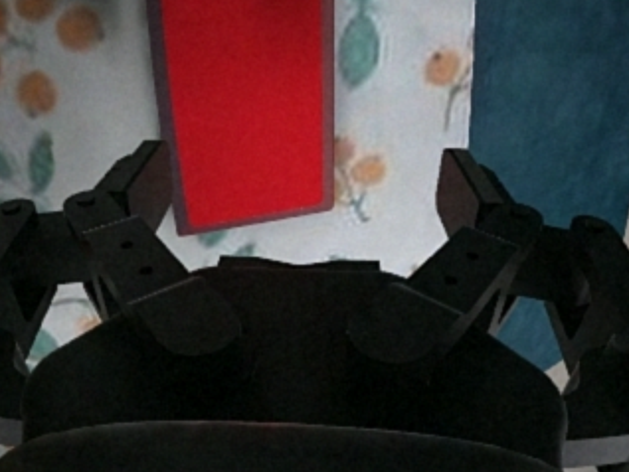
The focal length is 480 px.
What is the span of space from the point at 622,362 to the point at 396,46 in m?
0.197

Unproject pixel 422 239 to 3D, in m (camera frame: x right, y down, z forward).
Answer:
(0.068, 0.003, 0.300)

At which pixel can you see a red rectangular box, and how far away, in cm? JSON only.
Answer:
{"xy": [275, 44], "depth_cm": 19.8}

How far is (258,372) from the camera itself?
68mm

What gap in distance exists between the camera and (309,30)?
19.8 cm

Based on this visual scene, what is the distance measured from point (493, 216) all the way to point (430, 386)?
5.2 centimetres

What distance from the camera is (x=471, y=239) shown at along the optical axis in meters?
0.088

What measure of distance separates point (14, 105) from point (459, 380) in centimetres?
22.6

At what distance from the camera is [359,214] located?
0.277 meters

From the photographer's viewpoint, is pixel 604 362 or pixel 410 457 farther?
pixel 604 362

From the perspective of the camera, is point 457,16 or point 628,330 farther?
point 457,16

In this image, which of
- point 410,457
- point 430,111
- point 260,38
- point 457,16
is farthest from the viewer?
point 430,111

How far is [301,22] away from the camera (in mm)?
195

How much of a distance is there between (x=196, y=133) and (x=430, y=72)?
0.125m

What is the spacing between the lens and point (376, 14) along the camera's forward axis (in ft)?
0.706

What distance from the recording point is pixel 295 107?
0.710 feet

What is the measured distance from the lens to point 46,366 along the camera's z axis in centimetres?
6.4

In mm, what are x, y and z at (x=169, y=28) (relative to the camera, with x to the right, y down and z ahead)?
(-62, -86, 183)
